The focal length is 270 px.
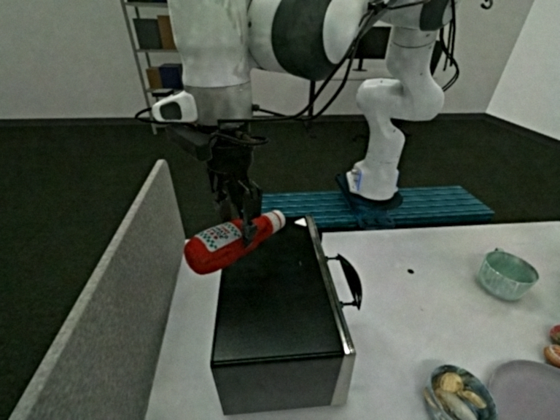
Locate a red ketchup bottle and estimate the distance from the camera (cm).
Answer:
(211, 249), 43.4 cm

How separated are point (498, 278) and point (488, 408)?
1.159 ft

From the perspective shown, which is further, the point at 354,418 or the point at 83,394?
the point at 354,418

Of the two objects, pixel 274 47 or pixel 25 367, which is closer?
pixel 274 47

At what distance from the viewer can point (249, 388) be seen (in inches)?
17.91

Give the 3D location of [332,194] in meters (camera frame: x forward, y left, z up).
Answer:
(1.234, -0.242, 0.072)

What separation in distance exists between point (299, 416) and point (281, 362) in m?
0.20

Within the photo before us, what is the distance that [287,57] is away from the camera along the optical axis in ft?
1.00

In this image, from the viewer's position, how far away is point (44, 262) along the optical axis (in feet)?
5.33

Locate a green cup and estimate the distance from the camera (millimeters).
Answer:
(503, 275), 825 millimeters

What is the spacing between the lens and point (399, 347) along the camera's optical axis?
0.64 m

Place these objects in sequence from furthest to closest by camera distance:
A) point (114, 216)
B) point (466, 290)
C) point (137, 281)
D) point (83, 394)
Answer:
point (114, 216), point (466, 290), point (137, 281), point (83, 394)

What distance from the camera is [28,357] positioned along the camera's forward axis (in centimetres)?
116.8

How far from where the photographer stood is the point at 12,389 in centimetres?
106.6

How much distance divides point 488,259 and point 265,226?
0.73 metres

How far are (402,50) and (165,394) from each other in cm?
95.7

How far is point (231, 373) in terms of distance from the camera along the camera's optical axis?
422mm

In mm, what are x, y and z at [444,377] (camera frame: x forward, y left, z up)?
(538, -329, -334)

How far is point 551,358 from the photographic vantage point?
0.60 meters

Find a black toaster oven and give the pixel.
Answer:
(267, 336)
